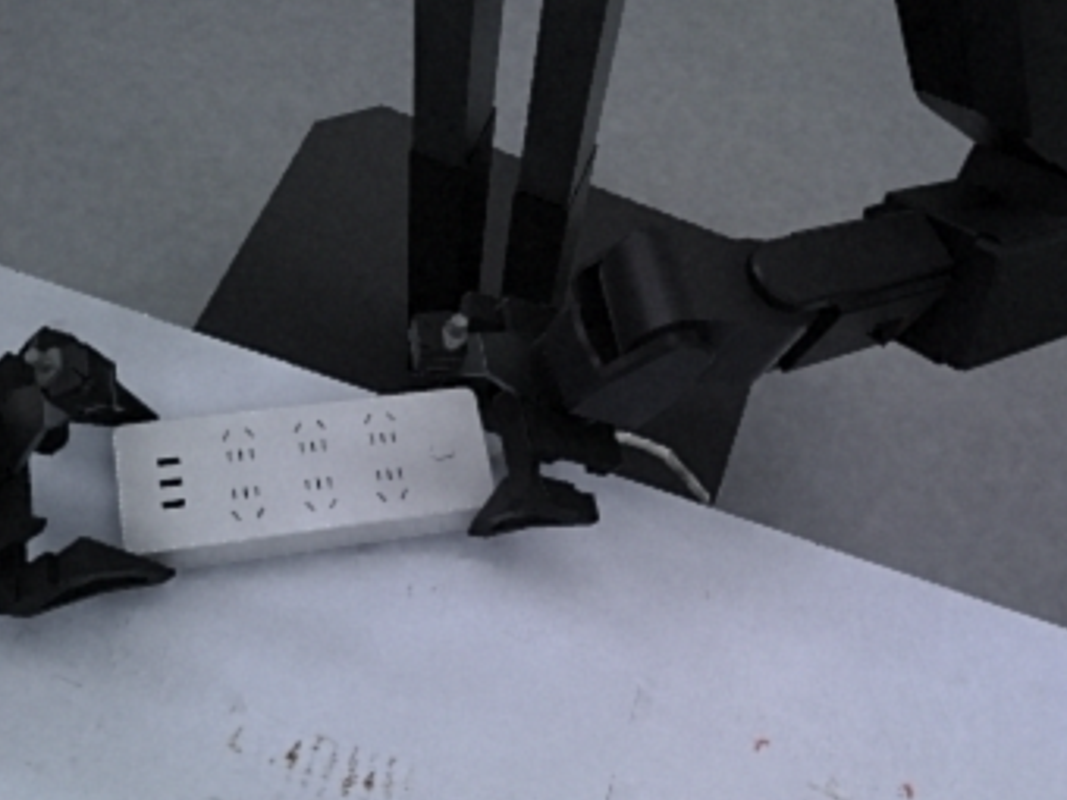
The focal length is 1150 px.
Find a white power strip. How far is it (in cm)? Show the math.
Location: (211, 462)
Edges: (302, 405), (318, 548)
Span in the image = sqrt((318 - 302)^2 + (548 - 405)^2) = 144 px
Actual span ≈ 9.0 cm
Distance from the camera = focal length * actual span / span in the image = 1150 * 9.0 / 144 = 71.9 cm
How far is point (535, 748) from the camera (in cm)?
67.7
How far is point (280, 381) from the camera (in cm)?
73.7
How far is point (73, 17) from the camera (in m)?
1.696
